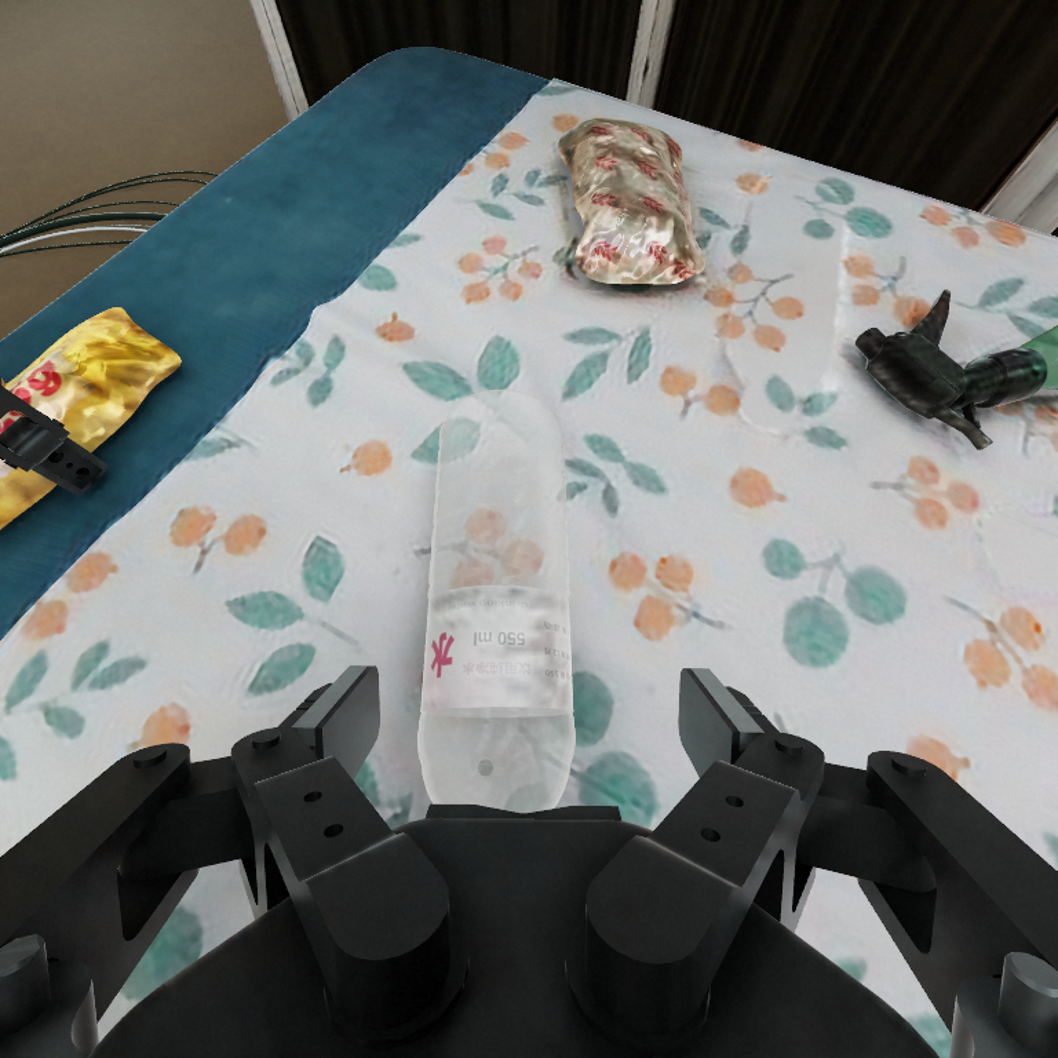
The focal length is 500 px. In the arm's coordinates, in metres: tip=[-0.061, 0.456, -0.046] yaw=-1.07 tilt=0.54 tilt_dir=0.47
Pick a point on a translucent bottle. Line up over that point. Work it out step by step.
Translucent bottle: pixel (515, 758)
Going straight down, the gripper lands at: (528, 699)
Offset right in the image ≈ -0.005 m
Offset up in the image ≈ -0.019 m
Image right, in the arm's axes = (cos(yaw), sin(yaw)) = (cos(-1.07), sin(-1.07)) = (0.480, -0.877)
Image up, in the arm's axes = (-sin(yaw), cos(yaw)) = (0.877, 0.480)
Move = offset right × image right + offset up × image up = -0.005 × (0.480, -0.877) + (-0.019) × (0.877, 0.480) = (-0.019, -0.005) m
Goal = tip + move = (-0.061, 0.456) + (-0.019, -0.005) = (-0.080, 0.451) m
Distance to move = √((-0.019)² + (-0.005)²) = 0.01965 m
Lined up before the move (within 0.02 m)? 0.01965 < 0.02, so yes
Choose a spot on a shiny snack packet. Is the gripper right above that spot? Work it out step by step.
Shiny snack packet: pixel (620, 230)
Going straight down, the gripper lands at: (528, 699)
Offset right in the image ≈ 0.058 m
Offset up in the image ≈ 0.291 m
Image right, in the arm's axes = (cos(yaw), sin(yaw)) = (cos(-1.07), sin(-1.07)) = (0.480, -0.877)
Image up, in the arm's axes = (-sin(yaw), cos(yaw)) = (0.877, 0.480)
Move = offset right × image right + offset up × image up = 0.058 × (0.480, -0.877) + 0.291 × (0.877, 0.480) = (0.283, 0.089) m
Goal = tip + move = (-0.061, 0.456) + (0.283, 0.089) = (0.222, 0.545) m
Distance to move = √(0.283² + 0.089²) = 0.297 m
Lined up (within 0.02 m)? 0.297 ≥ 0.02, so no
